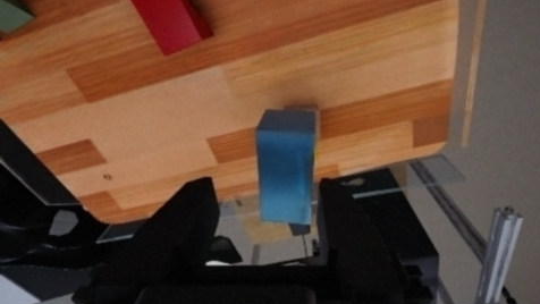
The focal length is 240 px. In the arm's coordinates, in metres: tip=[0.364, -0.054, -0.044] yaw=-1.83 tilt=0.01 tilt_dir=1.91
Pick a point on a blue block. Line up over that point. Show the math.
Blue block: at (284, 177)
Where the gripper would land: (270, 173)
Gap right in the image ≈ 0.007 m
Gap up in the image ≈ -0.002 m
Image right, in the arm's axes = (cos(yaw), sin(yaw)) = (cos(-1.83), sin(-1.83)) = (-0.256, -0.967)
Image up, in the arm's axes = (-sin(yaw), cos(yaw)) = (0.967, -0.256)
Move = gap right × image right + gap up × image up = 0.007 × (-0.256, -0.967) + (-0.002) × (0.967, -0.256) = (-0.004, -0.006) m
Goal = tip + move = (0.364, -0.054) + (-0.004, -0.006) = (0.360, -0.060) m
Length of the move = √((-0.004)² + (-0.006)²) = 0.007 m
Already lined up (within 0.02 m)? 0.007 < 0.02, so yes
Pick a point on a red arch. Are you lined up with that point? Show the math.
Red arch: at (168, 9)
Where the gripper would land: (270, 173)
Gap right in the image ≈ -0.066 m
Gap up in the image ≈ 0.073 m
Image right, in the arm's axes = (cos(yaw), sin(yaw)) = (cos(-1.83), sin(-1.83)) = (-0.256, -0.967)
Image up, in the arm's axes = (-sin(yaw), cos(yaw)) = (0.967, -0.256)
Move = gap right × image right + gap up × image up = -0.066 × (-0.256, -0.967) + 0.073 × (0.967, -0.256) = (0.087, 0.045) m
Goal = tip + move = (0.364, -0.054) + (0.087, 0.045) = (0.451, -0.009) m
Length of the move = √(0.087² + 0.045²) = 0.098 m
Lined up (within 0.02 m)? 0.098 ≥ 0.02, so no
